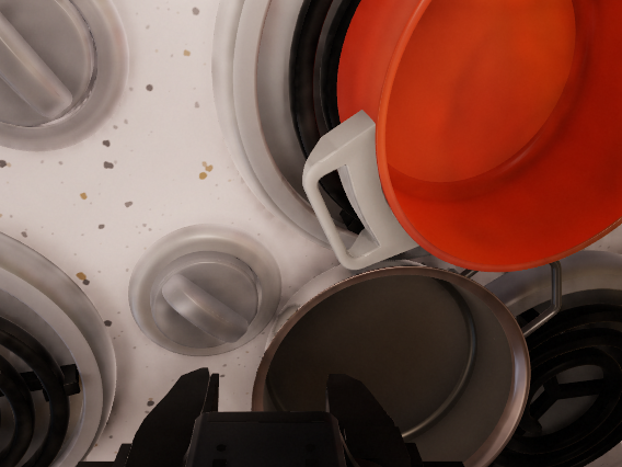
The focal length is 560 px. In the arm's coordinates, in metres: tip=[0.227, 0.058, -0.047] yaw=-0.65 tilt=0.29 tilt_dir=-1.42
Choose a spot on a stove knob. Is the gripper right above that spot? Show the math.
Stove knob: at (192, 284)
Spot straight below the gripper: (264, 382)
Gap right in the picture ~ -0.020 m
Gap up in the picture ~ 0.031 m
Picture right, in the arm's axes = (cos(yaw), sin(yaw)) = (cos(-0.65), sin(-0.65)) = (0.796, -0.605)
Picture up, in the arm's axes = (-sin(yaw), cos(yaw)) = (0.605, 0.796)
Move = gap right * picture right + gap up * picture up = -0.020 * (0.796, -0.605) + 0.031 * (0.605, 0.796) = (0.003, 0.037) m
New position = tip + move = (0.227, 0.058) + (0.003, 0.037) = (0.230, 0.095) m
Length of the move = sqrt(0.003**2 + 0.037**2) = 0.037 m
Lined up (within 0.02 m)? 0.037 >= 0.02, so no
